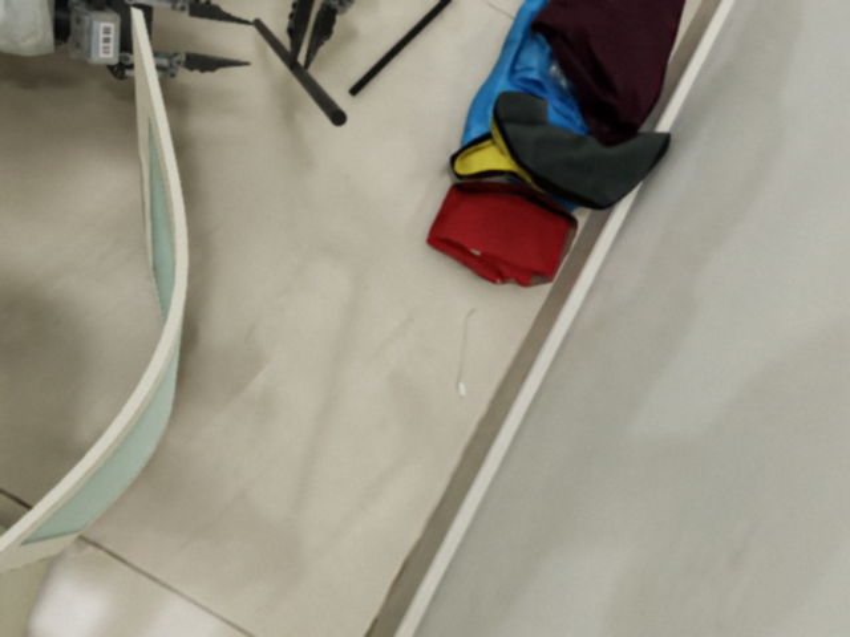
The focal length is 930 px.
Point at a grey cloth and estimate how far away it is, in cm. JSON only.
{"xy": [567, 159], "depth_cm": 108.8}
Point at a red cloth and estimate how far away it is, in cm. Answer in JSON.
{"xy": [480, 226], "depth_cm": 111.4}
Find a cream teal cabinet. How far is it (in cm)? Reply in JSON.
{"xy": [160, 185], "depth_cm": 63.9}
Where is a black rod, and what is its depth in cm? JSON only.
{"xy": [260, 27], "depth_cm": 97.2}
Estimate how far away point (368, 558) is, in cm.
104.5
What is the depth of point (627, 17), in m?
1.153
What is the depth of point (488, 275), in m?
1.107
